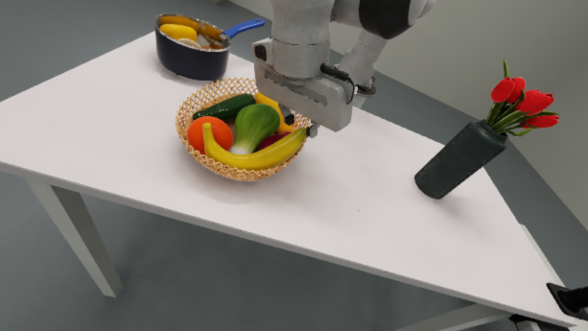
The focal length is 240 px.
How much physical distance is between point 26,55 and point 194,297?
177.1 cm

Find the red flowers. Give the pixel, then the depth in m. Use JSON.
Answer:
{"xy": [529, 111], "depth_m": 0.425}

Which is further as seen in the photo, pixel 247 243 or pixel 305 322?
pixel 247 243

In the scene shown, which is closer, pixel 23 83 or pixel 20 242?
pixel 20 242

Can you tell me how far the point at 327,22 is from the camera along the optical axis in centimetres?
33.6

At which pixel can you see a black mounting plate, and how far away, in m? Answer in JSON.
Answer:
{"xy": [551, 286], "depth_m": 0.526}

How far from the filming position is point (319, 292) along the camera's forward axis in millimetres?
1106

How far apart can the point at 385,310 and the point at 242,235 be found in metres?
1.118

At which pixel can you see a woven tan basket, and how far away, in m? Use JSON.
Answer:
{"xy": [218, 170], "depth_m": 0.408}

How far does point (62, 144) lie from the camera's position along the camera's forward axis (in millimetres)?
387

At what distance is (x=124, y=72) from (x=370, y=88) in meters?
0.892

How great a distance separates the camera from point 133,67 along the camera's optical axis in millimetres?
574

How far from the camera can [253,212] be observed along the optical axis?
0.411m

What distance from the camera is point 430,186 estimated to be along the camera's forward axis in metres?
0.603

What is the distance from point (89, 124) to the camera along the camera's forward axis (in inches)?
16.87

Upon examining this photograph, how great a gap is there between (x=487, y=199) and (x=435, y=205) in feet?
0.902

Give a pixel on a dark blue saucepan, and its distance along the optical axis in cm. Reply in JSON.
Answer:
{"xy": [214, 64], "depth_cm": 60.3}

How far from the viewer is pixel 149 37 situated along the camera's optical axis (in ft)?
2.247

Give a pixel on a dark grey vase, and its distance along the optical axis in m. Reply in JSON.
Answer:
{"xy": [440, 175], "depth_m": 0.577}

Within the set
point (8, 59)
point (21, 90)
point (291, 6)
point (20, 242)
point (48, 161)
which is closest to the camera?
point (291, 6)

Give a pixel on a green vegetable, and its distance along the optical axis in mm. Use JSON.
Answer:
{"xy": [255, 118], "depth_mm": 497}

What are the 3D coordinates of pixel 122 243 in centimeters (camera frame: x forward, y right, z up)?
(99.6, -69.3, -32.1)

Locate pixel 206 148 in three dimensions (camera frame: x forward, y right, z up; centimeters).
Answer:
(39.3, -13.8, 2.6)
